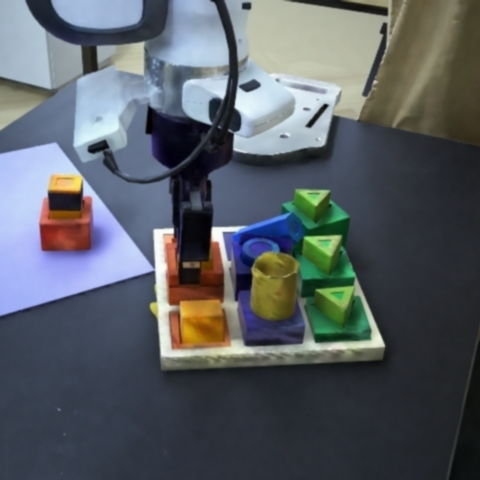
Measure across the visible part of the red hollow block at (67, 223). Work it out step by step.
Real size ~ 5.9 cm
Edges: (39, 223), (93, 223)
Size in pixels = 93 - 39 = 54 px
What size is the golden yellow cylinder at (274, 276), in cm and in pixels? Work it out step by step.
Real size ~ 6.3 cm
Edges: (270, 319), (277, 252)
Size in pixels = sqrt((277 - 270)**2 + (319 - 252)**2) = 67 px
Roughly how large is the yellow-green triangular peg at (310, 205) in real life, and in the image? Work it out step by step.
Real size ~ 3.8 cm
Edges: (294, 205), (328, 207)
Size in pixels = sqrt((328 - 294)**2 + (207 - 205)**2) = 34 px
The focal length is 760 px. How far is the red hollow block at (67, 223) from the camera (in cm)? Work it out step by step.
Depth = focal length * real size / size in pixels = 760 * 5.9 / 54 = 83.0 cm
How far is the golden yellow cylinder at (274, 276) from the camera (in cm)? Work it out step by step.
Depth = focal length * real size / size in pixels = 760 * 6.3 / 67 = 71.5 cm
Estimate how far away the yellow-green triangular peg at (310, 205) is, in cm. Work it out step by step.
Depth = focal length * real size / size in pixels = 760 * 3.8 / 34 = 84.9 cm
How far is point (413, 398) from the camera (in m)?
0.685
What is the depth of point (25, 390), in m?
0.676
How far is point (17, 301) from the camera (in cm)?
77.2
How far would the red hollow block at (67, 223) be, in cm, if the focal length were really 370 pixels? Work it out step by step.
Depth = focal length * real size / size in pixels = 370 * 5.9 / 54 = 40.4 cm
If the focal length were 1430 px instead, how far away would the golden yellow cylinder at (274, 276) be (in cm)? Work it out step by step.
Depth = focal length * real size / size in pixels = 1430 * 6.3 / 67 = 134.5 cm
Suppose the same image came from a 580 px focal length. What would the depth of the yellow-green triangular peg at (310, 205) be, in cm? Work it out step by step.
Depth = focal length * real size / size in pixels = 580 * 3.8 / 34 = 64.8 cm
